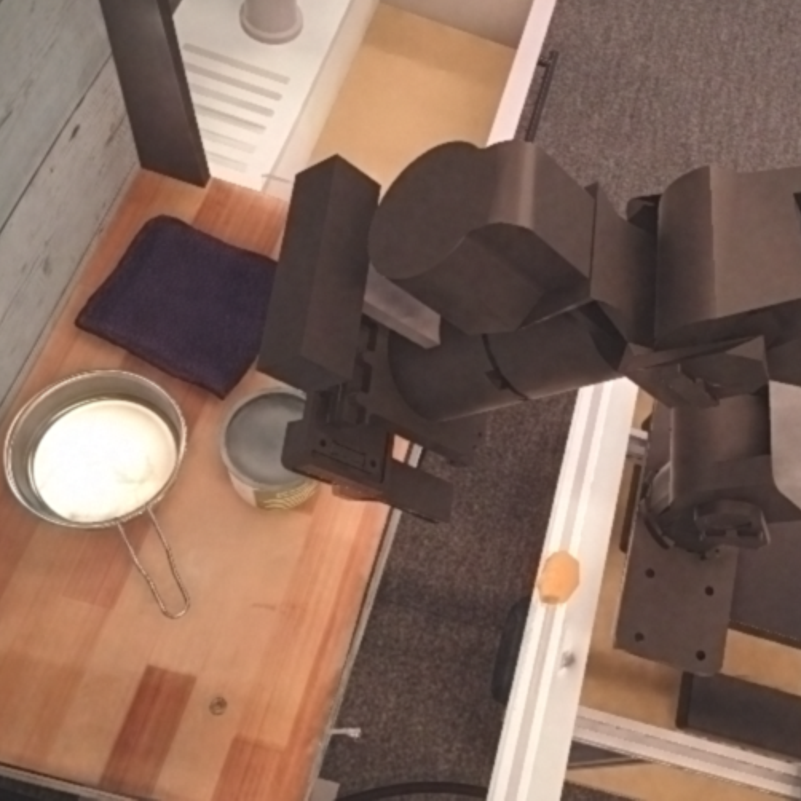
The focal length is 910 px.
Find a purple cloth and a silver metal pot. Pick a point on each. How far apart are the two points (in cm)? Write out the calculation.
Purple cloth: pixel (217, 311), depth ~ 61.1 cm
Silver metal pot: pixel (120, 436), depth ~ 57.0 cm
Gap in the image plane ~ 9.2 cm
Depth gap = 61.1 - 57.0 = 4.1 cm
Total distance = sqrt(gap in the image plane**2 + depth gap**2) = sqrt(9.2**2 + 4.1**2) = 10.1 cm
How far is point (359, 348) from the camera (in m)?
0.404
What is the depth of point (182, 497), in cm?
56.3
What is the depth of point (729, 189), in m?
0.337
